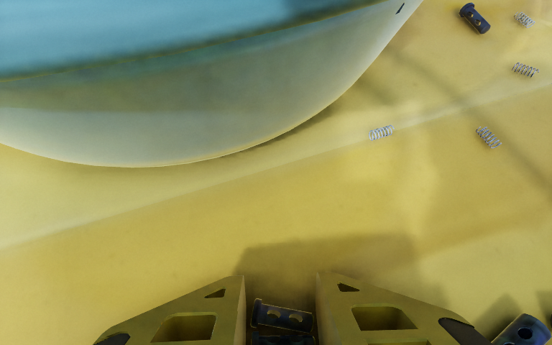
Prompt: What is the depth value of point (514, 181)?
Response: 11.7 centimetres

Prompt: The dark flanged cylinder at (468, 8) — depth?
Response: 15.9 centimetres

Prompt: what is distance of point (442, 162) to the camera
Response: 12.1 centimetres

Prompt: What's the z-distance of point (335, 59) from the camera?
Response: 7.8 centimetres

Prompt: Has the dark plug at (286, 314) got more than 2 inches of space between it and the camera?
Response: yes

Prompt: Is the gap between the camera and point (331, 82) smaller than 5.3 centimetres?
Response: no

